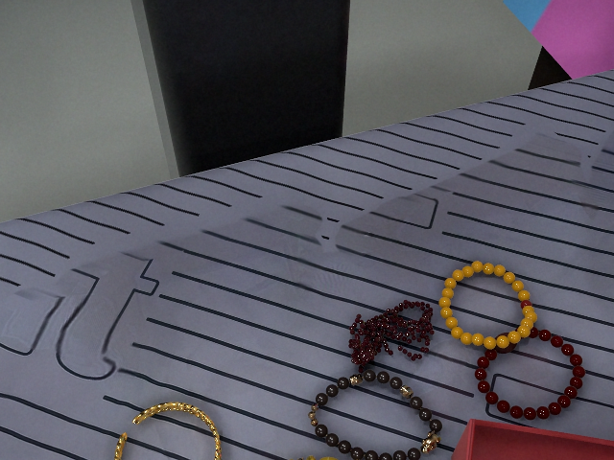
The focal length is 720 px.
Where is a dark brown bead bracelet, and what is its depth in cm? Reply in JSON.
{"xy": [404, 390], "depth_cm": 41.9}
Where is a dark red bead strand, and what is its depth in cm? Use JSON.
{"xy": [355, 344], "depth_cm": 43.7}
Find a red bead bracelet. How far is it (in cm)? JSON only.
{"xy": [542, 413], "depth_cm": 41.8}
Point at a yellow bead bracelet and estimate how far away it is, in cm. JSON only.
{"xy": [513, 338], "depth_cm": 43.5}
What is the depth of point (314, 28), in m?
0.560
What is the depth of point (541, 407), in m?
0.420
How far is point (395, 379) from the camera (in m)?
0.423
